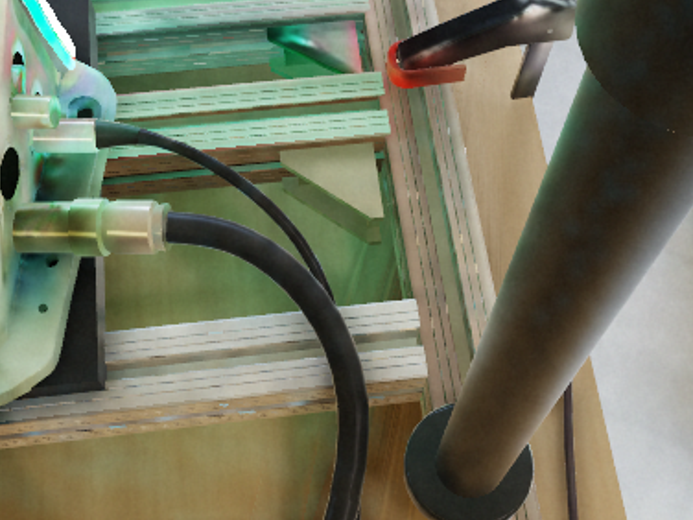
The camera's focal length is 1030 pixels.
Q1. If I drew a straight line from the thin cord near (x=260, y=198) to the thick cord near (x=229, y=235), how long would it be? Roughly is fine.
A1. 3 centimetres.

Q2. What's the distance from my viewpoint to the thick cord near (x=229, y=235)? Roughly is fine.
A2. 44 centimetres.

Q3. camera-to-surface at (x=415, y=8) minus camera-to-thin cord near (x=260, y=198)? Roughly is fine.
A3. 7 centimetres.

